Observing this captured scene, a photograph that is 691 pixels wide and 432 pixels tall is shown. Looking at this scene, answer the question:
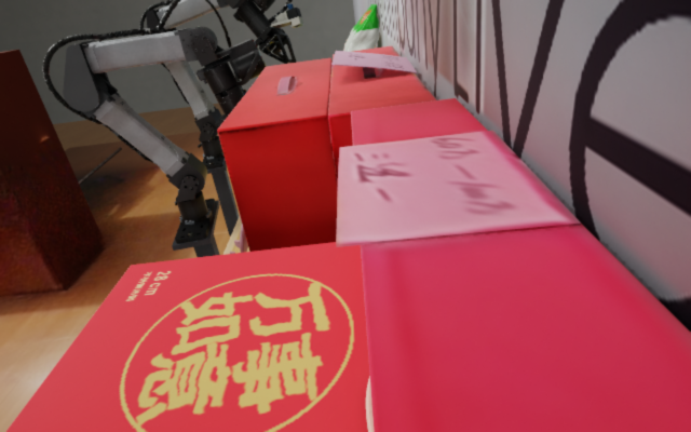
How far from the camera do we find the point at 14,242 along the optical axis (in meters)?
2.035

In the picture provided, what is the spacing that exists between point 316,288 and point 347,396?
11.5 centimetres

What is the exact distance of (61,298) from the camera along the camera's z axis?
2.108 m

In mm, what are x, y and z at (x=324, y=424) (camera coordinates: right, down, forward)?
(-12, 122, 256)

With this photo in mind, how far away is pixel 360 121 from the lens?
0.338 metres

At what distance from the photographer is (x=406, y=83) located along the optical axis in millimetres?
503

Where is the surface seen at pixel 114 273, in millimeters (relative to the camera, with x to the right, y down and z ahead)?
(-1189, 298, 2249)

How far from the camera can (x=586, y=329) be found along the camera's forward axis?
124mm

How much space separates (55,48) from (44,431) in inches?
31.57

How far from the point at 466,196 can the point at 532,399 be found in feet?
0.364

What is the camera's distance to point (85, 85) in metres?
0.846

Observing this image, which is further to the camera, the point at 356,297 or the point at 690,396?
the point at 356,297

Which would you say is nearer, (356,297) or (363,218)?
(363,218)

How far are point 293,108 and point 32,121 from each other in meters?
2.157

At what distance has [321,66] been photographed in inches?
28.01

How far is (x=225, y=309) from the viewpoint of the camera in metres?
0.363

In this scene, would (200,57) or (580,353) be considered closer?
(580,353)
